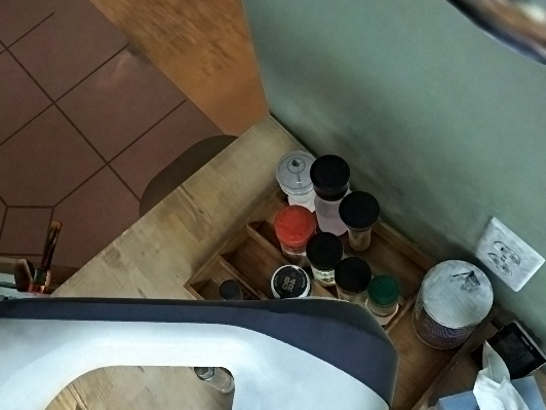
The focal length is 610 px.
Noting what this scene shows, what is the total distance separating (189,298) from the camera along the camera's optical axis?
940mm

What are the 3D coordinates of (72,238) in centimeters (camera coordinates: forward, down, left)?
(204.6, 11.5, 68.3)

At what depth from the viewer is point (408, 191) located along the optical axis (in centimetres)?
81.1

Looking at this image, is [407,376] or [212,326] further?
[407,376]

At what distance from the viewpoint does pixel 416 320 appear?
82.6cm

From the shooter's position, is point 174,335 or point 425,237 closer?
point 174,335

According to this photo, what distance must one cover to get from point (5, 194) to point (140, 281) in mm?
1412

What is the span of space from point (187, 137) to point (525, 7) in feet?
6.050

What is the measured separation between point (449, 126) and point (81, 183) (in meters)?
1.739

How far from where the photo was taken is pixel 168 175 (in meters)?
1.493

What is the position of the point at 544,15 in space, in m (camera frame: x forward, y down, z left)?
(0.357, -0.108, -0.155)

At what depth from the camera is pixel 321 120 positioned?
0.895 metres

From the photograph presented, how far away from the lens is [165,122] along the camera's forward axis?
7.167ft

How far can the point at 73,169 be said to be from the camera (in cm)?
215.8

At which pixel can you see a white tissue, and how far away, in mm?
(490, 380), 617 mm

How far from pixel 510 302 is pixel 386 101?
0.320 metres

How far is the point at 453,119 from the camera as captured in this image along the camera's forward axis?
23.44 inches

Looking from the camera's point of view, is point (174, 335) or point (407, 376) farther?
point (407, 376)
